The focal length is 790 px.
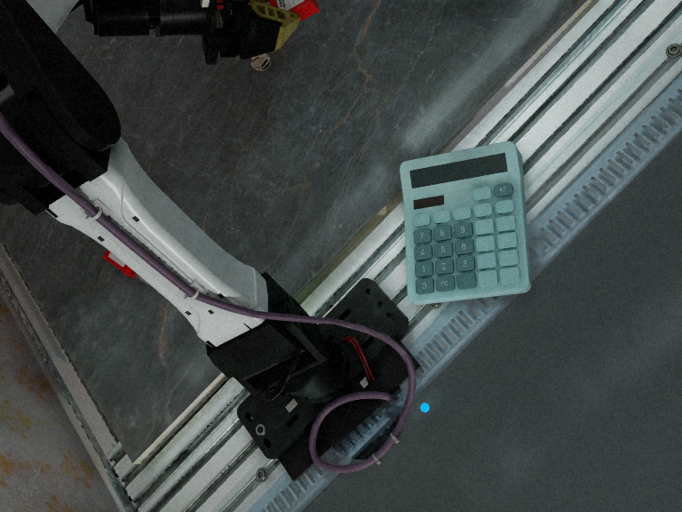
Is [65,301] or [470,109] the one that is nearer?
[470,109]

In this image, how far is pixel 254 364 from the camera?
69.0 cm

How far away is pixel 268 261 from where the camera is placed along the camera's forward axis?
0.865 m

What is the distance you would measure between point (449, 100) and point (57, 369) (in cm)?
60.8

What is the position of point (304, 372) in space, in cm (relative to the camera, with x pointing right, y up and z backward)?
(-3.4, -10.6, -72.2)

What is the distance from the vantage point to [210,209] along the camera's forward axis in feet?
3.020

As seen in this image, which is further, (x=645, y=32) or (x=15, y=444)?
(x=15, y=444)

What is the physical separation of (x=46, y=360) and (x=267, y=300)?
50.6 cm

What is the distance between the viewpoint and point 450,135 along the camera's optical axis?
2.656 feet

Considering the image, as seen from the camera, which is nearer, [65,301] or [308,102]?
[308,102]

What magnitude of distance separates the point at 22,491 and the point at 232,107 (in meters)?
0.488

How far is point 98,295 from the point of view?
3.151 ft

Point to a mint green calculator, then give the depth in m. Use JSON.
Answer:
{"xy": [462, 195], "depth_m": 0.767}

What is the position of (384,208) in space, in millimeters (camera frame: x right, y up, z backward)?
(45, 50, -823)

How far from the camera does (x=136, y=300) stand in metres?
0.932

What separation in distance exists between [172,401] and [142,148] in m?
0.328

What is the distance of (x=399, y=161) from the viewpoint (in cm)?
82.8

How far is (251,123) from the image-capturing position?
92.8cm
